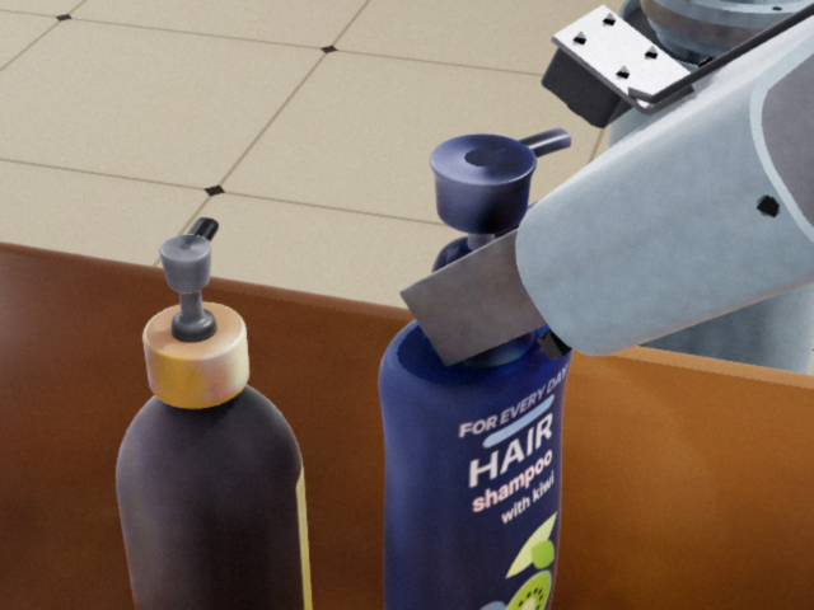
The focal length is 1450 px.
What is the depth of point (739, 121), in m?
0.31
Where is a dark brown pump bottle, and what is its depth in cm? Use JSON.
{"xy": [241, 492], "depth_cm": 55.1}
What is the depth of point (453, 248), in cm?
48.7
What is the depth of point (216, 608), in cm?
57.4
